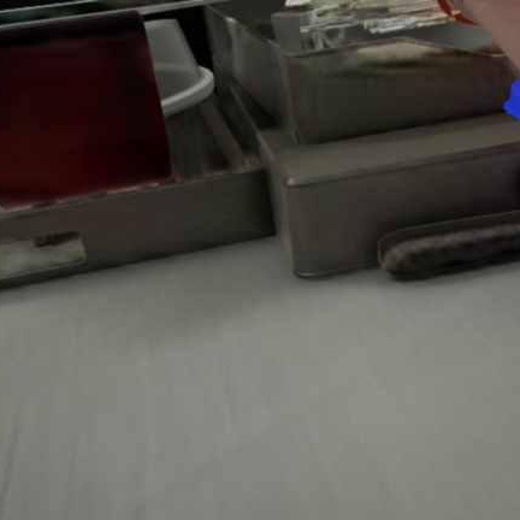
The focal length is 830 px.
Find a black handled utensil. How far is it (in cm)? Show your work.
Location: (399, 244)
Opposite edges: (462, 219), (470, 263)
Apparent span = √((470 − 462)² + (263 − 219)²) = 45 px
Actual span ≈ 1.9 cm
Depth = focal length × actual span / apparent span = 830 × 1.9 / 45 = 35.0 cm
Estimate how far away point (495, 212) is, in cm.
36.4
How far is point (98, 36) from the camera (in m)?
0.398
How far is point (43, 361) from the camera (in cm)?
31.6
